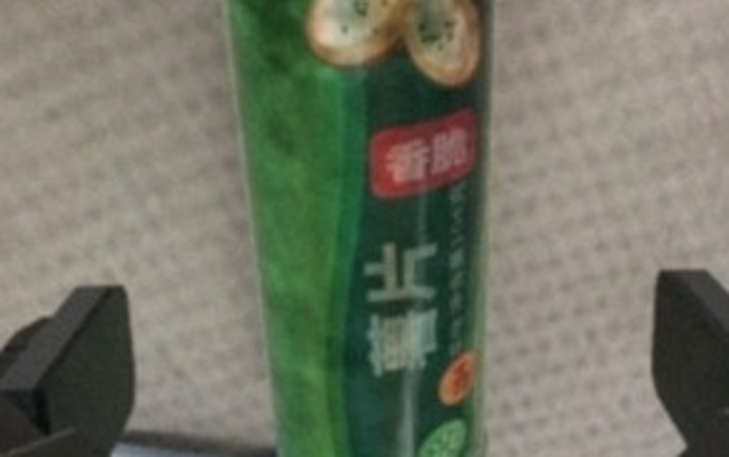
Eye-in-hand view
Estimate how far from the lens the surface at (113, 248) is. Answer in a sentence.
Looking through the camera, the surface at (113, 248) is about 308 millimeters away.
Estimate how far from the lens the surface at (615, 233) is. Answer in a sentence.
Looking through the camera, the surface at (615, 233) is about 305 millimeters away.
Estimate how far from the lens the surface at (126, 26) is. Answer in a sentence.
Looking through the camera, the surface at (126, 26) is about 266 millimeters away.
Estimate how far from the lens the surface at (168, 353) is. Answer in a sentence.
Looking through the camera, the surface at (168, 353) is about 332 millimeters away.
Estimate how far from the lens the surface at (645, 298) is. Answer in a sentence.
Looking through the camera, the surface at (645, 298) is about 319 millimeters away.
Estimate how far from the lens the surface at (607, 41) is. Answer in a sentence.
Looking through the camera, the surface at (607, 41) is about 268 millimeters away.
